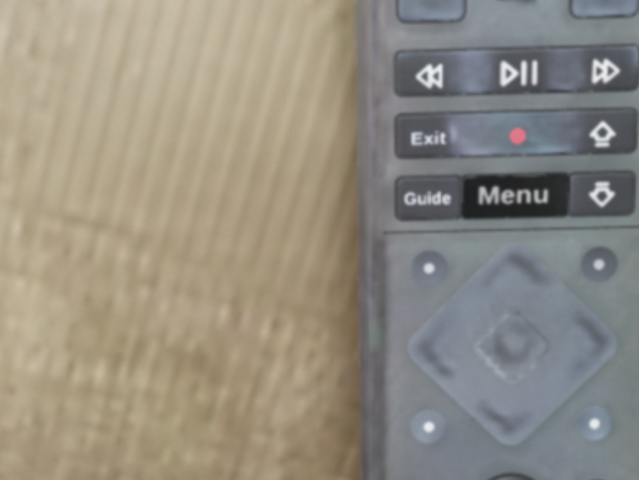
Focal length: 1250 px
Report the depth value at the surface at 464,423. Answer: 0.198 m
What's the depth of the surface at 194,448 in this frame? Answer: 0.221 m
For this image, determine the depth of the surface at 126,323. Answer: 0.209 m
